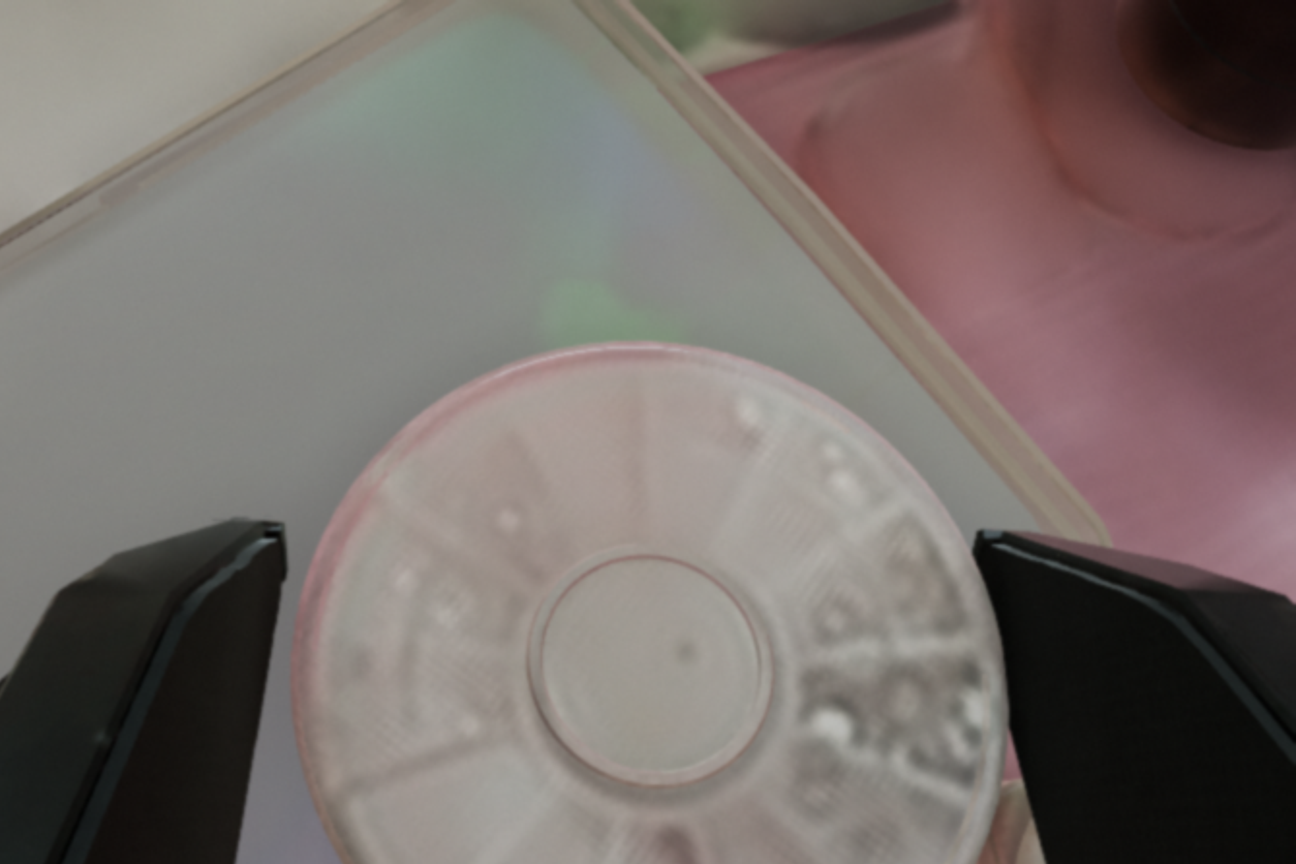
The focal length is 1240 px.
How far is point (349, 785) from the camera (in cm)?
9.7
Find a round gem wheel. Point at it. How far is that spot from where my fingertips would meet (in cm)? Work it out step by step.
Where the fingertips would meet: pixel (643, 549), depth ~ 10.9 cm
Round gem wheel: pixel (599, 628), depth ~ 10.2 cm
Ahead = object depth - fingertip depth = 10.2 - 10.9 = -0.7 cm
Right of the fingertips ~ -0.4 cm
Down from the fingertips ~ 0.6 cm
Distance = sqrt(ahead**2 + right**2 + down**2) = sqrt((-0.7)**2 + (-0.4)**2 + 0.6**2) = 1.0 cm
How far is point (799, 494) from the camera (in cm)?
10.6
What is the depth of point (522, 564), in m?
0.103
